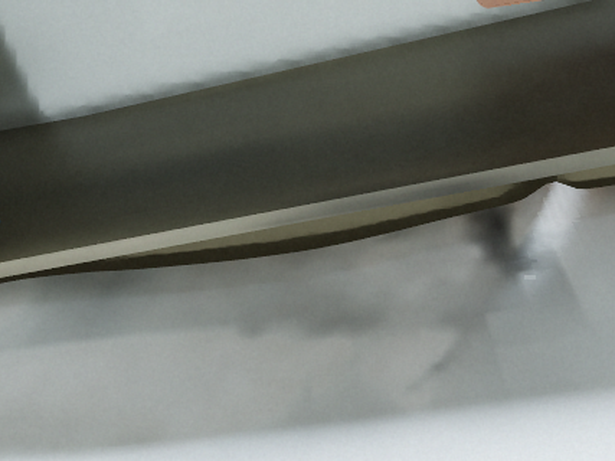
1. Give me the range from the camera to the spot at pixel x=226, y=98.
740 mm
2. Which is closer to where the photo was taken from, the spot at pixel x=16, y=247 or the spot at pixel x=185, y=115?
the spot at pixel x=16, y=247
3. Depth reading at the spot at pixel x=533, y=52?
625 mm
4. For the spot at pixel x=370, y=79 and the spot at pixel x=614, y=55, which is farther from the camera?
the spot at pixel x=370, y=79
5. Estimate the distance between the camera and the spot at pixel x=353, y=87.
669 mm
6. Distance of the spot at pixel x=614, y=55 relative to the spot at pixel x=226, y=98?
443 mm
